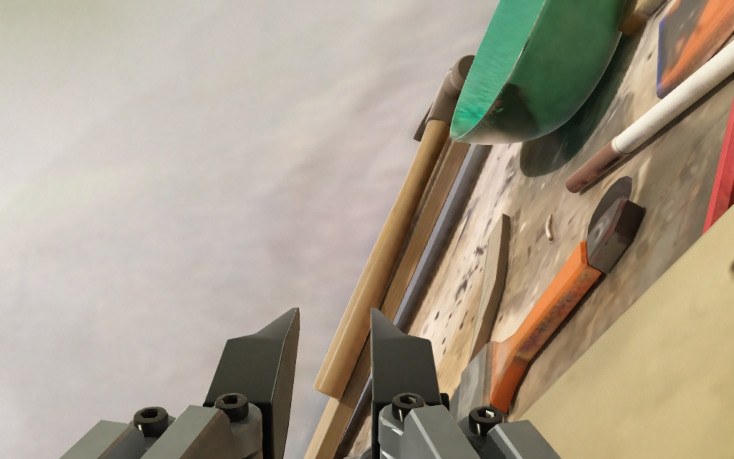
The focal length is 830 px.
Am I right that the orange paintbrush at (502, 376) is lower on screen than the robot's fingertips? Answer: Yes.
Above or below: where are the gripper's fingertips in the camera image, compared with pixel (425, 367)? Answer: Above.
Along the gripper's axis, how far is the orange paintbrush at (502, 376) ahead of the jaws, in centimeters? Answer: 18.8 centimeters.
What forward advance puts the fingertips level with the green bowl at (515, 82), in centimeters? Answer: 30.0 centimeters.
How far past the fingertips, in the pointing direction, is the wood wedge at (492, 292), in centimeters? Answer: 29.9 centimeters.
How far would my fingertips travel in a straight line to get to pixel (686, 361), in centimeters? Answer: 10.0 centimeters.
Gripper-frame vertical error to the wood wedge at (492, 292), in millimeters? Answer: Down 115 millimeters.
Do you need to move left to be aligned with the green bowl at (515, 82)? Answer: No.
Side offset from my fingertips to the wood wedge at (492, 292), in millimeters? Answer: Right 87 millimeters.
